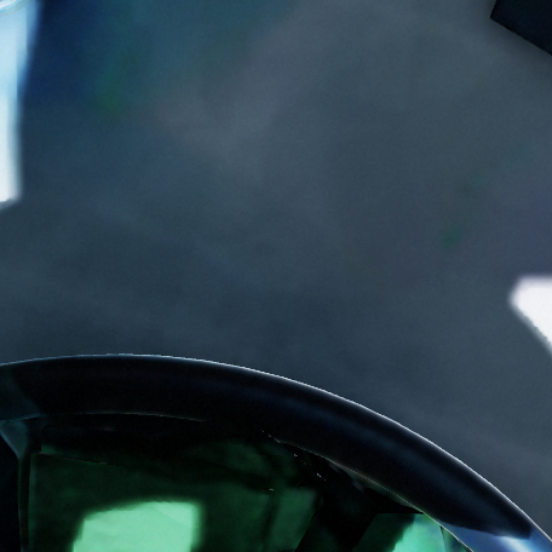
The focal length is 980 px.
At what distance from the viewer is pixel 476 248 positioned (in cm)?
28.7

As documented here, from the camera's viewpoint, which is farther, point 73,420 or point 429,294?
point 429,294

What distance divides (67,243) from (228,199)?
48 millimetres

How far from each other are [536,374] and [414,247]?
0.05 meters

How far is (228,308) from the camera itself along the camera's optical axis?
0.28 meters

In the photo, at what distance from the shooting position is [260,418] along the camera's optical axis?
199 millimetres

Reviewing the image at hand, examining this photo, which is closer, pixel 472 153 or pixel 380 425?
pixel 380 425

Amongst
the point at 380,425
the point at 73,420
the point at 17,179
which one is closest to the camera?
the point at 380,425

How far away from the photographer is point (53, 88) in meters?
0.28

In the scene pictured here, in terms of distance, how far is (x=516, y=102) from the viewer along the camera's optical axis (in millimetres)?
285

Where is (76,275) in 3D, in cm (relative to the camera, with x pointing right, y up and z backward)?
(-5.7, 0.0, -28.0)

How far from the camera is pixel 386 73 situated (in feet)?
0.93

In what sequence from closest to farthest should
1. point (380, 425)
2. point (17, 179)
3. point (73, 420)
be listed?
1. point (380, 425)
2. point (73, 420)
3. point (17, 179)

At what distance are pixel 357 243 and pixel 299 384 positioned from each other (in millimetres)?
91

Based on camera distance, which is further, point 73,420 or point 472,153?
point 472,153

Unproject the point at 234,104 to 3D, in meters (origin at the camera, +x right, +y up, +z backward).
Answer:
(-0.012, 0.048, -0.280)

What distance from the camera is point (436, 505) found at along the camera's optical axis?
204 millimetres

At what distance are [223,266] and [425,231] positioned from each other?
0.06 m

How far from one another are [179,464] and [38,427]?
0.04m

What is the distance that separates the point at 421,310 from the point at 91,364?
12.2 cm

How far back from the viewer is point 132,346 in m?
0.28

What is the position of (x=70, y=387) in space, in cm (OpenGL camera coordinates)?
(-4.1, -2.2, -19.4)

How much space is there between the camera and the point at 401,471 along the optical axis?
0.20m
